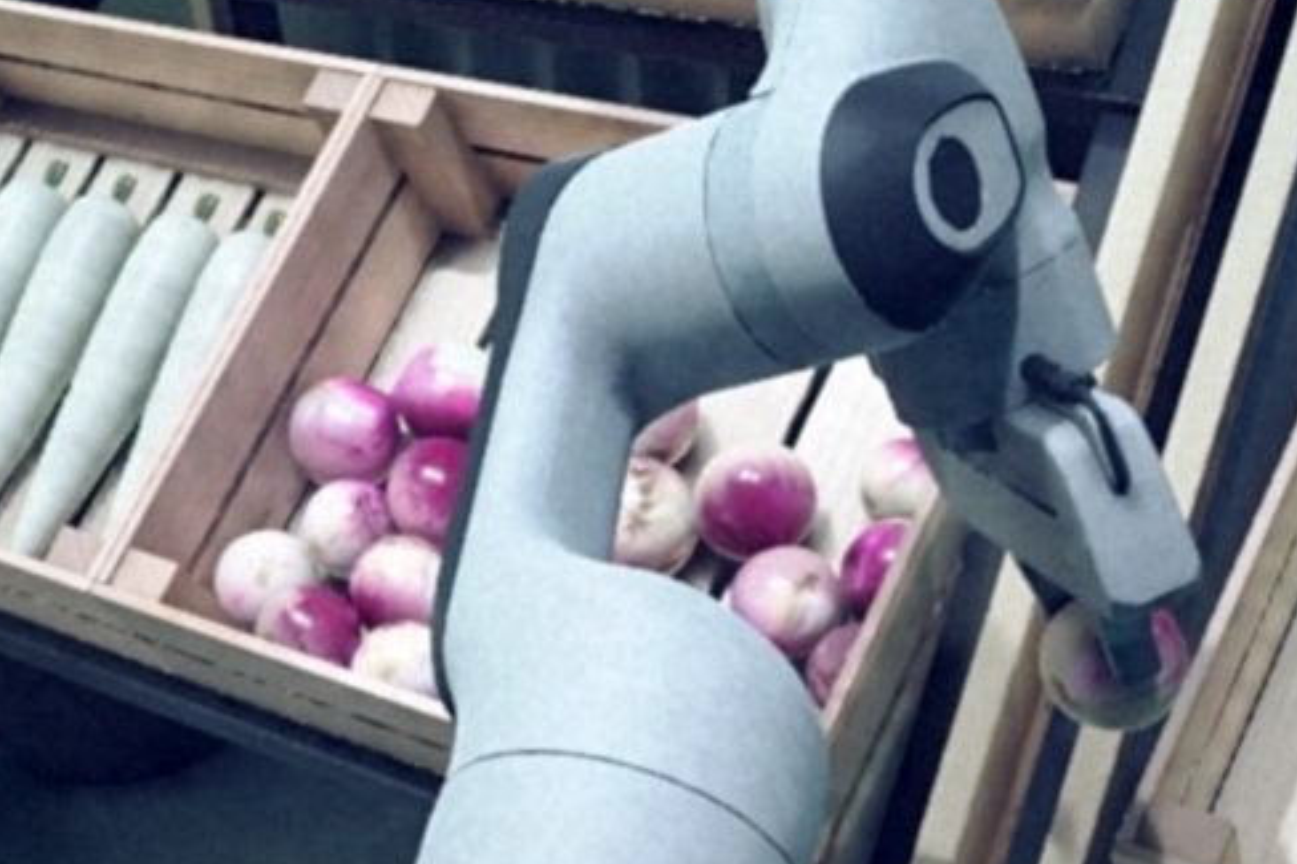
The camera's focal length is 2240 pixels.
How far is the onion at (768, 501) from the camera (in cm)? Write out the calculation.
True size ~ 6.6 cm
Opposite edges: (694, 501), (817, 501)
Size in the image = 817 - 694 = 123 px
Distance = focal length * true size / size in the image = 2240 * 6.6 / 123 = 120.2 cm
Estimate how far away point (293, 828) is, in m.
1.840
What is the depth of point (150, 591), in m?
1.258
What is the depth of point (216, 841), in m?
1.841
